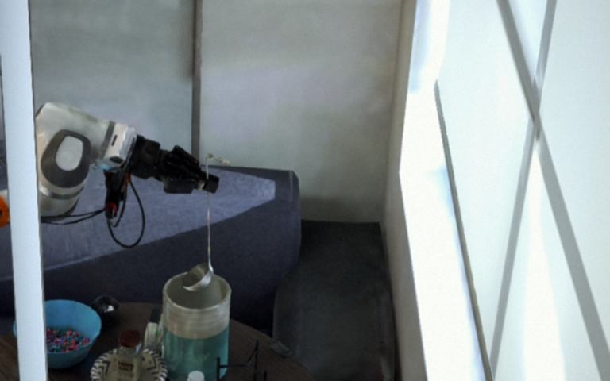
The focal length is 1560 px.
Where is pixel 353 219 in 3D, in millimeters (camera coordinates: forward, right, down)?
(4694, 147, 87)

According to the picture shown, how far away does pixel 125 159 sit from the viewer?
112.16 inches

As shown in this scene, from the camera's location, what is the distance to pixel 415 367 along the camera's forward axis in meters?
3.680

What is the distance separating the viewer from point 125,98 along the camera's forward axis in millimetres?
4455

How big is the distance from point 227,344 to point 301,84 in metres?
1.474

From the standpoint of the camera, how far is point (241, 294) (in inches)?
168.75

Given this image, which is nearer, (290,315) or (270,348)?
(270,348)

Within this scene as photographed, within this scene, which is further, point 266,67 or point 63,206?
point 266,67

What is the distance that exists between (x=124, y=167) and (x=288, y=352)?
0.589 metres

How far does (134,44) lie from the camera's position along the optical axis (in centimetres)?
436.5

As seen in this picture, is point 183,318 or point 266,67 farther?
point 266,67

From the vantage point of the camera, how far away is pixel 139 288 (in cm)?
427.6

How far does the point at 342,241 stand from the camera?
4.389 metres

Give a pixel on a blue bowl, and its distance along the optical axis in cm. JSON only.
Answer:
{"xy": [83, 314], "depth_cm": 319.2}

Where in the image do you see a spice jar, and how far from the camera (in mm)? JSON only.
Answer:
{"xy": [131, 365], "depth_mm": 3054}

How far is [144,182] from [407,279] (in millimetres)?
819

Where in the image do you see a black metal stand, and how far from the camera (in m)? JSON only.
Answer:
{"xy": [249, 360], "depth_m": 3.026}

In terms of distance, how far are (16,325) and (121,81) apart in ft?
11.153

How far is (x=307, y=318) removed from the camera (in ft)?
13.344

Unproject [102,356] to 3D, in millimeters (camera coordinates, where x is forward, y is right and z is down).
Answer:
(3096, -403, 331)
